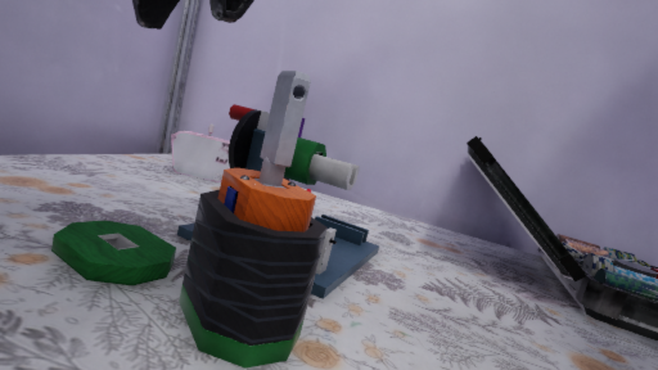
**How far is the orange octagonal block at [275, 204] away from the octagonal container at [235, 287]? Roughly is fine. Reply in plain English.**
Estimated: 2 in.

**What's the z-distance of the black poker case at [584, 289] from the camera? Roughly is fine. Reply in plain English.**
18 in or so.

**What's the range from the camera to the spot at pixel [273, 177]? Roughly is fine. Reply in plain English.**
Close to 9 in.

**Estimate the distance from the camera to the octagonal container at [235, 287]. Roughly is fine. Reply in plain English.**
It's 8 in away.

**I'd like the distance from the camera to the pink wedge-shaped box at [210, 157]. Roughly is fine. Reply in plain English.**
That's 26 in.

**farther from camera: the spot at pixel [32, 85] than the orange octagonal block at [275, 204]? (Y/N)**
Y

